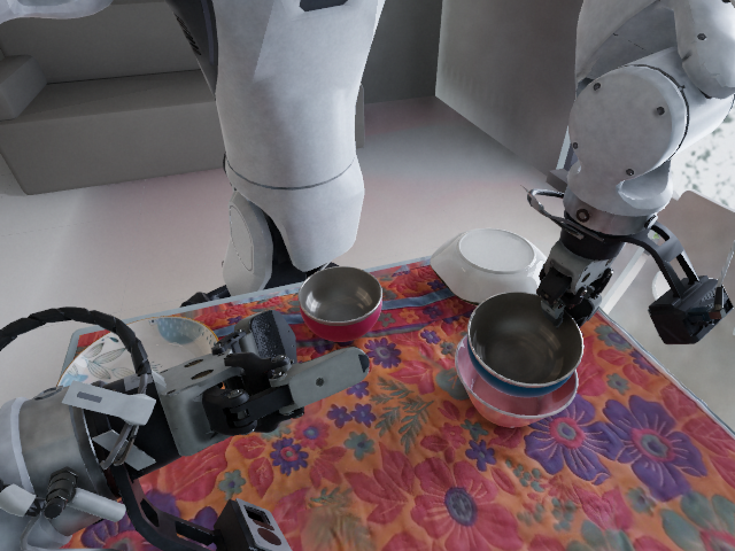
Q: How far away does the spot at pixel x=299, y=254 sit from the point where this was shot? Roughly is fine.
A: The camera is 31 inches from the spot at pixel x=299, y=254.
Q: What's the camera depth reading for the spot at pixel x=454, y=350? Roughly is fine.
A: The spot at pixel x=454, y=350 sits about 24 inches away.
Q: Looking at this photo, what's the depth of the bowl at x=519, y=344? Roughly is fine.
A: I'd estimate 21 inches.
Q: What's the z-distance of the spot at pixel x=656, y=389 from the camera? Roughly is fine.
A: Its depth is about 22 inches.
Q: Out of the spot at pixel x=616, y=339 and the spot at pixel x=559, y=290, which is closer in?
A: Looks like the spot at pixel x=559, y=290.
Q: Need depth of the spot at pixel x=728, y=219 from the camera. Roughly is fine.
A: Estimated at 24 inches.
